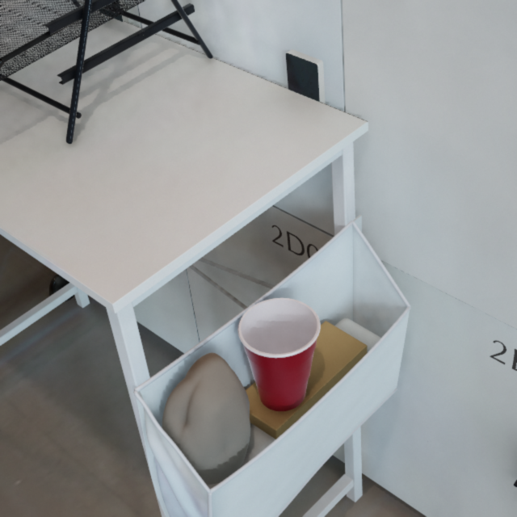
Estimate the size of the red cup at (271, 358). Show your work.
True size ≈ 13.5 cm
Edge pixels: (262, 403), (285, 298)
Size in pixels = √((285 − 262)² + (403 − 298)²) = 107 px
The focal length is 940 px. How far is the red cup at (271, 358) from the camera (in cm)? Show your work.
Distance = focal length × true size / size in pixels = 940 × 13.5 / 107 = 118.6 cm
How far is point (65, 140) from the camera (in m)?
1.153
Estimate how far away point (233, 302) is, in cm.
162.1
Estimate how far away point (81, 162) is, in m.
1.112
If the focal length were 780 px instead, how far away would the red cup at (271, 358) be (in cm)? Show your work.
Distance = focal length × true size / size in pixels = 780 × 13.5 / 107 = 98.4 cm
